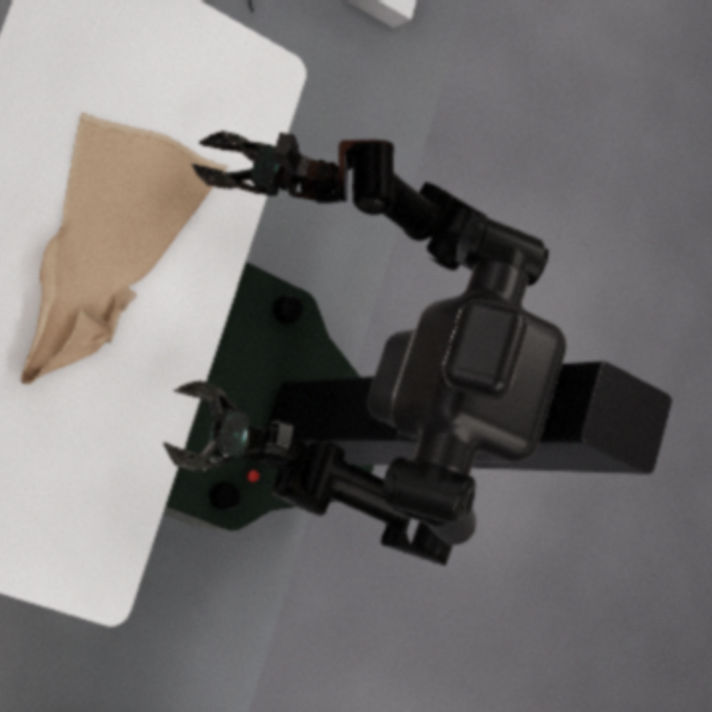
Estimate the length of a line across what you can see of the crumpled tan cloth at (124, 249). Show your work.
Actual size ≈ 44.3 cm
Endpoints: (98, 351), (156, 132)
Size in pixels = √((156 - 98)² + (351 - 132)²) = 227 px
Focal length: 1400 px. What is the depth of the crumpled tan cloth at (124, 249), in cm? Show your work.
Distance = focal length · actual size / size in pixels = 1400 · 44.3 / 227 = 273.2 cm
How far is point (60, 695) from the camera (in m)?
3.340
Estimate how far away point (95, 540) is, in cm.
257.7
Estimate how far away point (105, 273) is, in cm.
259.2
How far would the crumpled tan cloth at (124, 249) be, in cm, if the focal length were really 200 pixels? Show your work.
Distance = focal length · actual size / size in pixels = 200 · 44.3 / 227 = 39.0 cm
